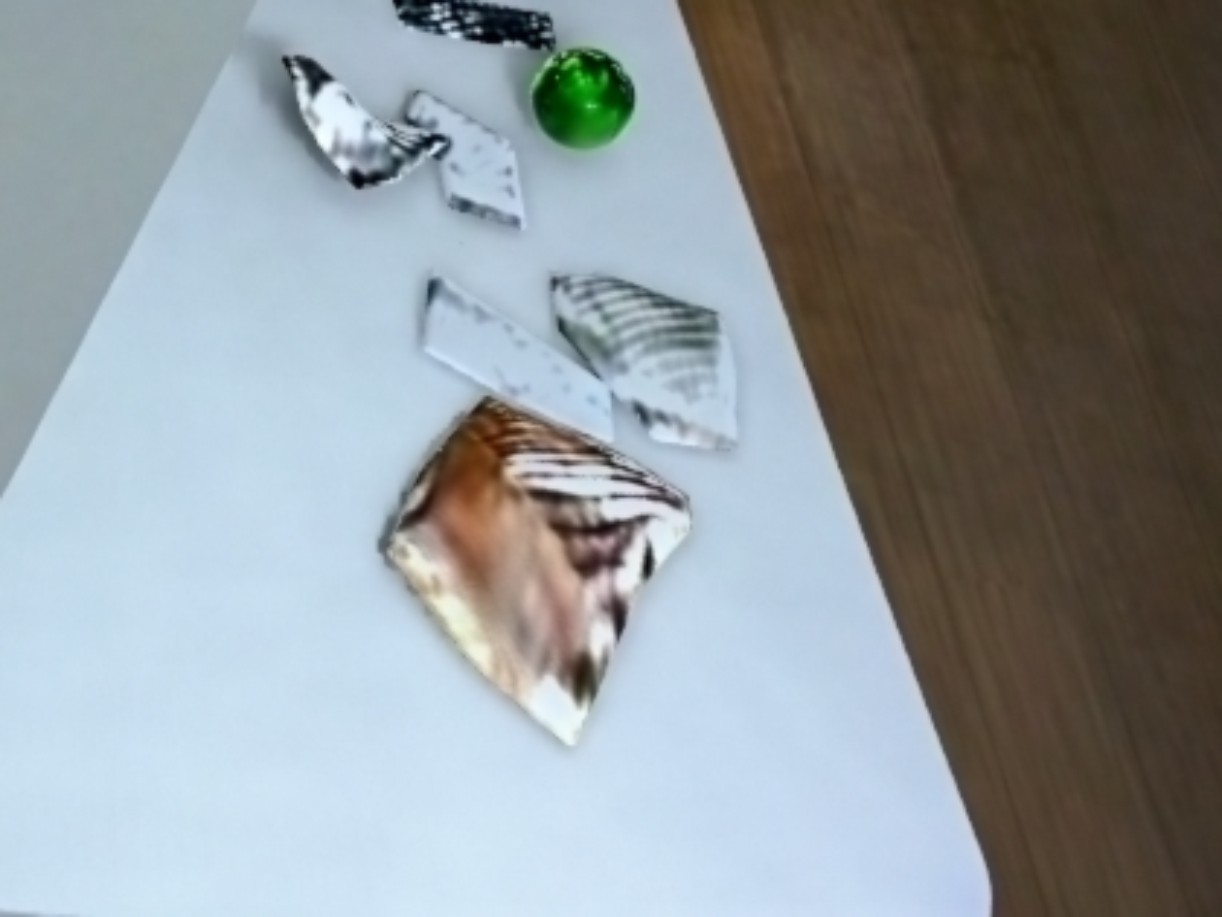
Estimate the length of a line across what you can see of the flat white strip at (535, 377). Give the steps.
Physical size ≈ 13.3 cm
Edges: (425, 306), (613, 428)
Apparent size = √((613 − 425)² + (428 − 306)²) = 224 px
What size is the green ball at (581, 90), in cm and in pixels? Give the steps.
Physical size ≈ 6.4 cm
Edges: (581, 47), (581, 151)
Apparent size = 151 − 47 = 104 px
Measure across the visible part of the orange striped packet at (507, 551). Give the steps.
Physical size ≈ 14.3 cm
Edges: (407, 498), (628, 617)
Apparent size = √((628 − 407)² + (617 − 498)²) = 251 px
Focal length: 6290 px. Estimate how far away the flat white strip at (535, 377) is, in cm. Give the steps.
Distance from the camera = focal length × physical size ÷ apparent size = 6290 × 13.3 ÷ 224 = 373.5 cm
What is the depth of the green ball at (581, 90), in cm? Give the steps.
Distance from the camera = focal length × physical size ÷ apparent size = 6290 × 6.4 ÷ 104 = 387.1 cm
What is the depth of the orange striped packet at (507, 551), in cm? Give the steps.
Distance from the camera = focal length × physical size ÷ apparent size = 6290 × 14.3 ÷ 251 = 358.4 cm
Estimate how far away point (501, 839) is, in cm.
344.8
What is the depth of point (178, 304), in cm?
366.9
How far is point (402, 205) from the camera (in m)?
3.802
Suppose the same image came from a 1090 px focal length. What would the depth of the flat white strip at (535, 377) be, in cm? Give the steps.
Distance from the camera = focal length × physical size ÷ apparent size = 1090 × 13.3 ÷ 224 = 64.7 cm
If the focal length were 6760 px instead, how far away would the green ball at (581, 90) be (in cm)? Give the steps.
Distance from the camera = focal length × physical size ÷ apparent size = 6760 × 6.4 ÷ 104 = 416.0 cm
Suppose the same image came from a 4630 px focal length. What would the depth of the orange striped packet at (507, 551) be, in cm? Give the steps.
Distance from the camera = focal length × physical size ÷ apparent size = 4630 × 14.3 ÷ 251 = 263.8 cm
